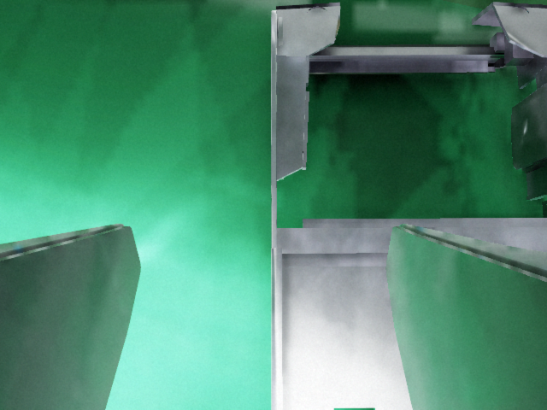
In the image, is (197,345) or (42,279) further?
(197,345)

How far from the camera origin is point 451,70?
19.5cm

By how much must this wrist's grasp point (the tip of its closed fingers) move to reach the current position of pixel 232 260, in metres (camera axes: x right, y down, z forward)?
(-0.010, 0.010, 0.073)

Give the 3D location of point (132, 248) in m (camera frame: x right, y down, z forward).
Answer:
(-0.025, 0.008, 0.108)

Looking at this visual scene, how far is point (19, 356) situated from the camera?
0.215 ft

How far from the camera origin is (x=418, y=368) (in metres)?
0.089

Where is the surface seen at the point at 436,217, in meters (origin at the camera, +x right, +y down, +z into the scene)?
(0.050, 0.004, 0.186)

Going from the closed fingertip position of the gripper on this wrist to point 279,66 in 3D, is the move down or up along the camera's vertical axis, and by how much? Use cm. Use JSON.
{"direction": "up", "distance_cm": 4.1}

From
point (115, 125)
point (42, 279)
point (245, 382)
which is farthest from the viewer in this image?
point (115, 125)

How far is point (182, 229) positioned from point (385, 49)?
8.1 cm

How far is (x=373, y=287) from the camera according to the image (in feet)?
0.472

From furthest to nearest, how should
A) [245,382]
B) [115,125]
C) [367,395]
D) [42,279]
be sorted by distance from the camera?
1. [115,125]
2. [245,382]
3. [367,395]
4. [42,279]

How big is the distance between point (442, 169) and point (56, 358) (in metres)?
0.143

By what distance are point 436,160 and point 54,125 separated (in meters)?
0.122

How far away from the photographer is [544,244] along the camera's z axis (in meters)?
0.143

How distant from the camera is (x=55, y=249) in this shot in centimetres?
7.4

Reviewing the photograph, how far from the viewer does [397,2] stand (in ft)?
0.685

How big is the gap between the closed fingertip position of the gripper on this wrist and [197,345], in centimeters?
7.7

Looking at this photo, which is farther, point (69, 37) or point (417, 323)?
point (69, 37)

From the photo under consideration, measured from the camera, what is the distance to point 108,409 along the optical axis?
0.172m

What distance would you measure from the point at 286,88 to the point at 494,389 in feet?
0.341

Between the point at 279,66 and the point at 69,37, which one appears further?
the point at 69,37

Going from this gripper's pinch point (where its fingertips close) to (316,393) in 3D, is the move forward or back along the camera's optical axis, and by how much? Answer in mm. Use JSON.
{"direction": "forward", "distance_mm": 31}

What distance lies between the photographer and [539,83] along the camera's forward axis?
0.168 meters

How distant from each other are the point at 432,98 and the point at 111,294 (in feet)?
0.449

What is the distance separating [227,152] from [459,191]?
73 millimetres

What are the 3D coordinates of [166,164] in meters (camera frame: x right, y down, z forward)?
(-0.034, -0.013, 0.193)
